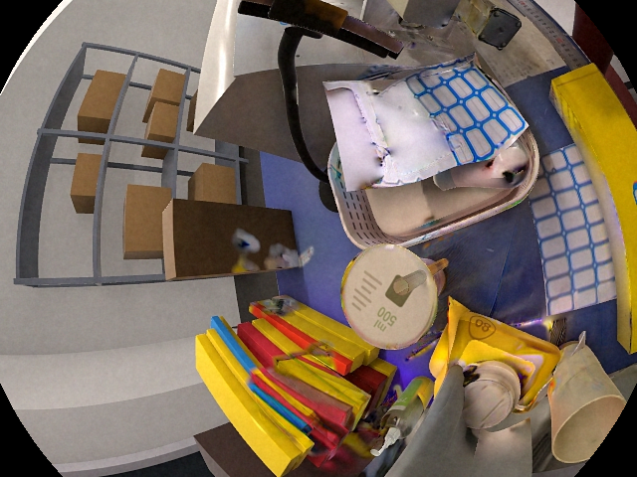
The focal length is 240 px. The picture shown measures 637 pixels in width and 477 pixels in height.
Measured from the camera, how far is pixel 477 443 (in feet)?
0.52

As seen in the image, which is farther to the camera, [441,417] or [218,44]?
[218,44]

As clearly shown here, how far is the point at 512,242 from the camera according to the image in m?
0.23

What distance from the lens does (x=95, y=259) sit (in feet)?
3.15

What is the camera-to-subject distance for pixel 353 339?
1.138ft

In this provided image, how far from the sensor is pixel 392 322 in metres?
0.20

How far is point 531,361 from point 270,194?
0.56 m

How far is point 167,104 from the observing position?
1.48 meters

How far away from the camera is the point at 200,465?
1.231 ft

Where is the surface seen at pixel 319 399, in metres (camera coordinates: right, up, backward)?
(0.002, -0.199, -0.251)

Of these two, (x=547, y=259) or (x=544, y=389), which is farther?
(x=547, y=259)

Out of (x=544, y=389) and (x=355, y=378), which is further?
(x=355, y=378)

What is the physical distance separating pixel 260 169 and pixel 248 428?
1.87m

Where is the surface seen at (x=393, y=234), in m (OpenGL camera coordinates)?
(0.093, 0.006, -0.288)

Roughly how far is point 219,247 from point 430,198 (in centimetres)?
30.0

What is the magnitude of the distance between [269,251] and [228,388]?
0.782ft

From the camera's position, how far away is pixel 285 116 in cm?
26.3
